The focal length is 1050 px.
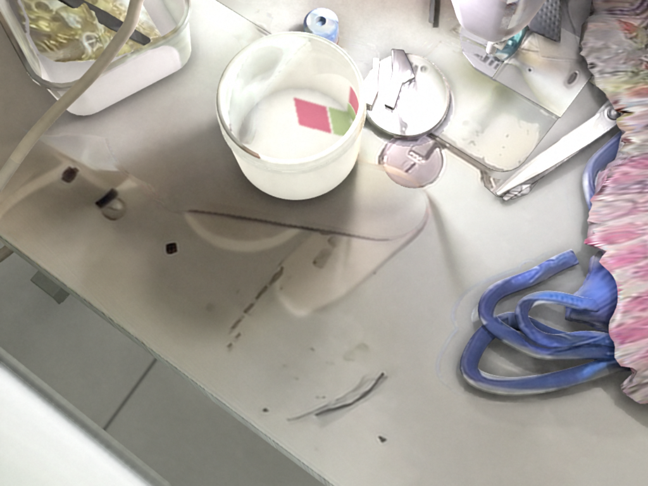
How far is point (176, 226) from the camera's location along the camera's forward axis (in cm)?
72.6

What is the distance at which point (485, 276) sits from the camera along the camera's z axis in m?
0.704

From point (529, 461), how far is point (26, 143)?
38.5 cm

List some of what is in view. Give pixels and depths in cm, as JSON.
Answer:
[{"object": "blue fabric straps", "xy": [597, 301], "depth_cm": 67.6}, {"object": "white plastic tub", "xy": [312, 90], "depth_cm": 75.3}]

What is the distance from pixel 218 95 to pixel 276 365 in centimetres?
18.0

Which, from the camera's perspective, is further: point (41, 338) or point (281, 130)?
point (41, 338)

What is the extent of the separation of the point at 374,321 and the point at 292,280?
0.062 metres

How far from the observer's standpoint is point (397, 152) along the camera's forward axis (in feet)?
2.421

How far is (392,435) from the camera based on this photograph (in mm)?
671

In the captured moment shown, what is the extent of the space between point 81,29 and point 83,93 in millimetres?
64

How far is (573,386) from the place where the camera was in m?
0.676

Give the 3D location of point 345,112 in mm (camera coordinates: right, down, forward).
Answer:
(15, -92, 746)

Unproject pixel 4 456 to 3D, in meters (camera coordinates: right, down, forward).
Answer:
(-0.061, 0.041, 0.199)

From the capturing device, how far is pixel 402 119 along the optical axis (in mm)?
739

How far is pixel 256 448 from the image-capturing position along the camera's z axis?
56.15 inches

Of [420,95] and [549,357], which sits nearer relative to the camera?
[549,357]

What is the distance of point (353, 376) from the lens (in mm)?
685

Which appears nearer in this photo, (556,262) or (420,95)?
(556,262)
